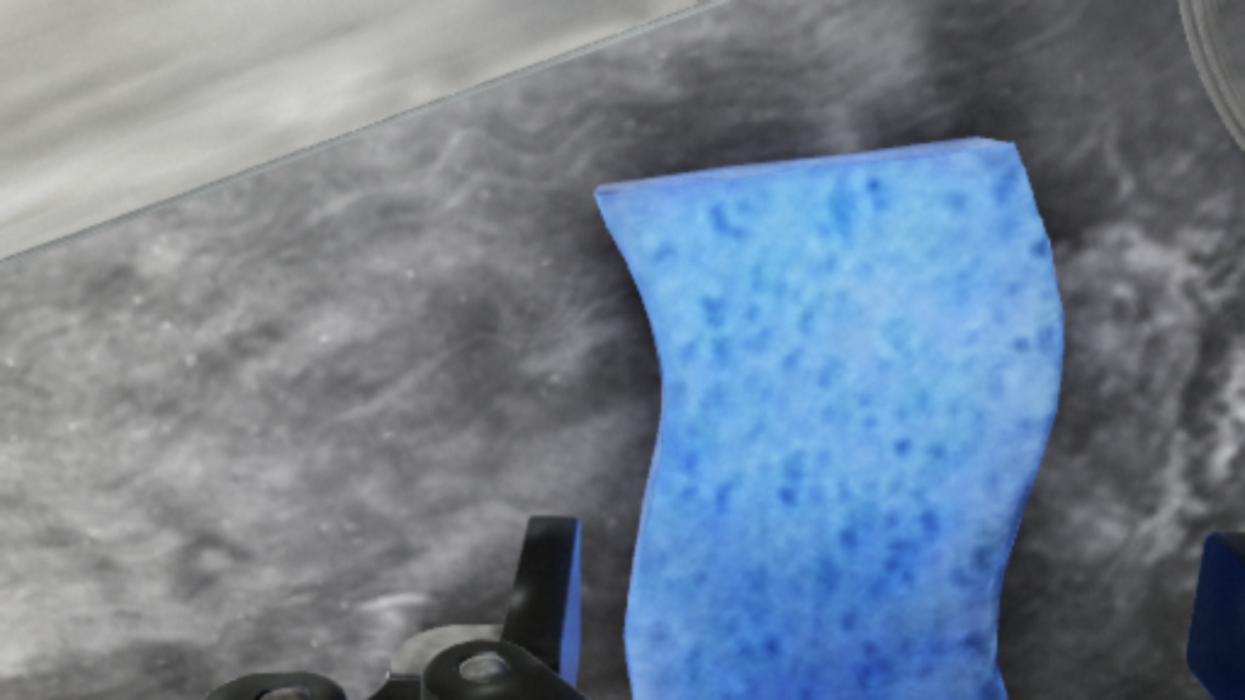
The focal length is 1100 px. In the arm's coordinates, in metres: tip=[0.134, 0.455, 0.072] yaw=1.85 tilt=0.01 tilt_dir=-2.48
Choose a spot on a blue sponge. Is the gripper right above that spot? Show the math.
Blue sponge: pixel (844, 402)
Where the gripper would land: (841, 483)
Offset right in the picture ≈ 0.000 m
Offset up in the picture ≈ 0.016 m
Picture right, in the arm's axes = (cos(yaw), sin(yaw)) = (cos(1.85), sin(1.85)) = (-0.276, 0.961)
Picture up, in the arm's axes = (-sin(yaw), cos(yaw)) = (-0.961, -0.276)
Move = offset right × picture right + offset up × picture up = 0.000 × (-0.276, 0.961) + 0.016 × (-0.961, -0.276) = (-0.015, -0.004) m
New position = tip + move = (0.134, 0.455) + (-0.015, -0.004) = (0.119, 0.451) m
Distance to move = √((-0.015)² + (-0.004)²) = 0.016 m
Lined up (within 0.02 m)? 0.016 < 0.02, so yes
